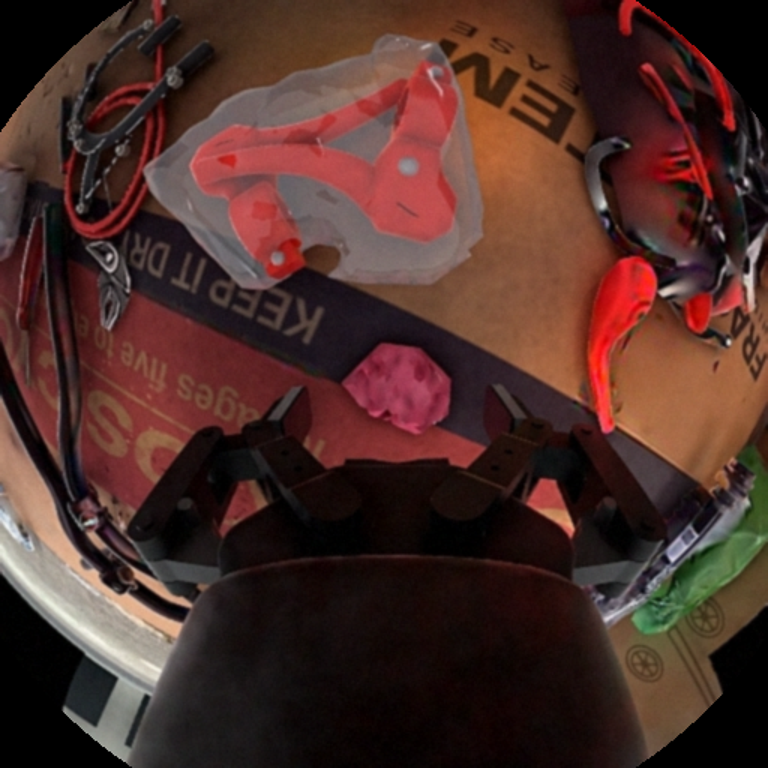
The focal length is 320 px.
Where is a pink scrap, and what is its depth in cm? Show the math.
Location: (390, 377)
Opposite edges: (369, 355), (436, 422)
Apparent size = √((436 - 369)² + (422 - 355)²) = 95 px
Real size ≈ 5.4 cm
Depth = focal length × real size / apparent size = 320 × 5.4 / 95 = 18.2 cm
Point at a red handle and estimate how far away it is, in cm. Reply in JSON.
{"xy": [629, 278], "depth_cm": 12.8}
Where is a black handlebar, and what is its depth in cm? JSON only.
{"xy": [57, 266], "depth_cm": 13.0}
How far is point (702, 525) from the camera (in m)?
0.164
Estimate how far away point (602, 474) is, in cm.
7.3
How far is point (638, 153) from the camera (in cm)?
10.1
